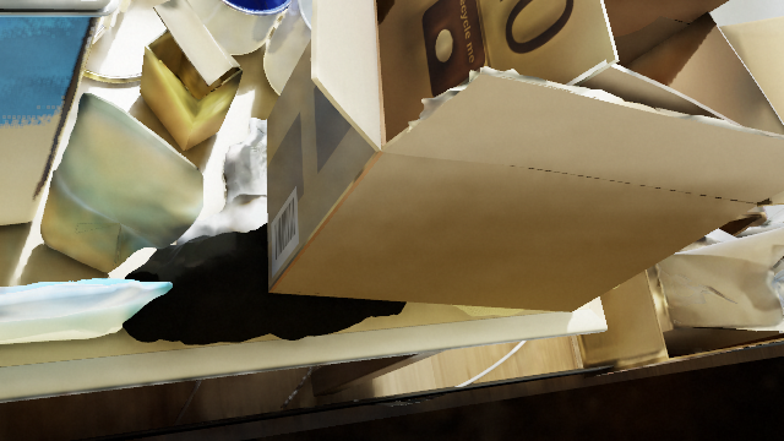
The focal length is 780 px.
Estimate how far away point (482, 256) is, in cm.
59.0
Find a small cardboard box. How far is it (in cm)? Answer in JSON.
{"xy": [199, 66], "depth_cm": 62.0}
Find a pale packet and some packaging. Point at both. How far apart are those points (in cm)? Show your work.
Pale packet: at (109, 300), depth ≈ 44.3 cm
Packaging: at (115, 207), depth ≈ 55.0 cm
Difference in the image plane ≈ 6.4 cm
Depth difference = 55.0 - 44.3 = 10.7 cm
Straight-line distance = sqrt(difference in the image plane^2 + depth difference^2) = sqrt(6.4^2 + 10.7^2) = 12.5 cm
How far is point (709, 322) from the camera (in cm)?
158.2
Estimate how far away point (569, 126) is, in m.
0.42
